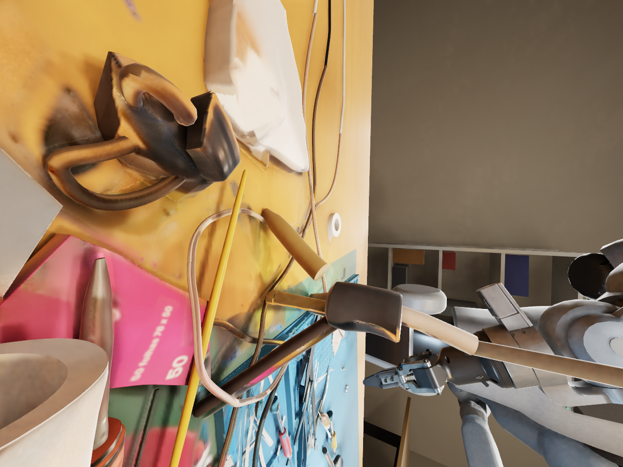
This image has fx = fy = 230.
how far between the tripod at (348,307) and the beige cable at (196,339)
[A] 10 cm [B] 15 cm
[A]
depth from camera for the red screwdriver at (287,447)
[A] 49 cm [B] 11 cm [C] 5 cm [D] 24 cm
[D]
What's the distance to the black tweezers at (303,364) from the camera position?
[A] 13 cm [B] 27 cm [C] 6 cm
[B]
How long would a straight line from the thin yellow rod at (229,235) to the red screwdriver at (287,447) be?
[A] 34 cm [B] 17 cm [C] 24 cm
[C]
